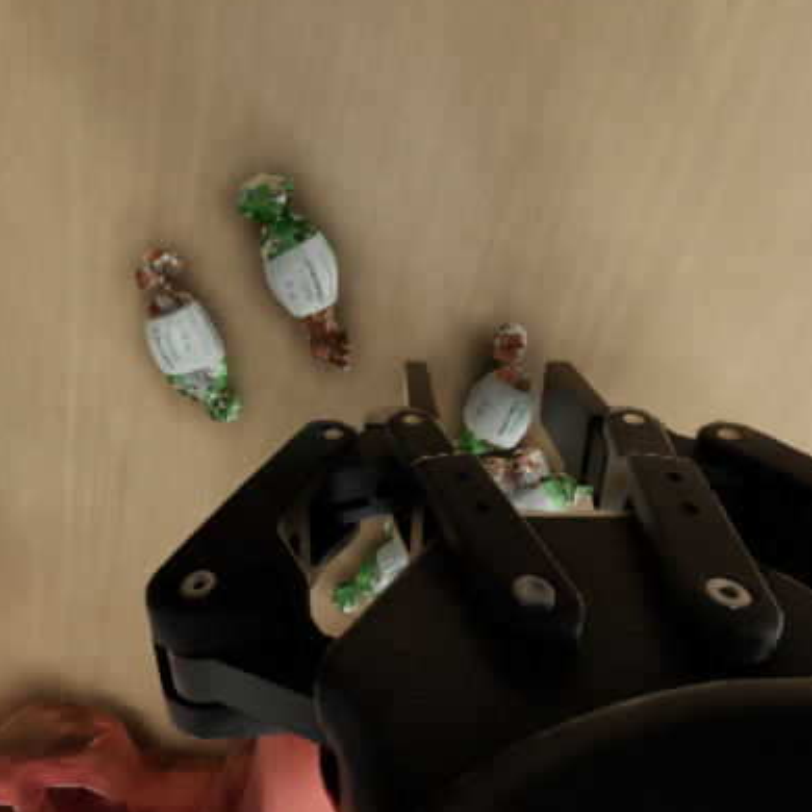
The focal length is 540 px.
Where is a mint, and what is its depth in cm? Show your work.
Position in the image: (509, 400)
Edge pixels: (485, 451), (525, 333)
Apparent size = √((525 - 485)² + (451 - 333)²) = 125 px
Real size ≈ 4.2 cm
Distance = focal length × real size / apparent size = 540 × 4.2 / 125 = 18.1 cm
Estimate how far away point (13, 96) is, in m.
0.159
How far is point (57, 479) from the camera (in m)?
0.206
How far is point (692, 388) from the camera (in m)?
0.181
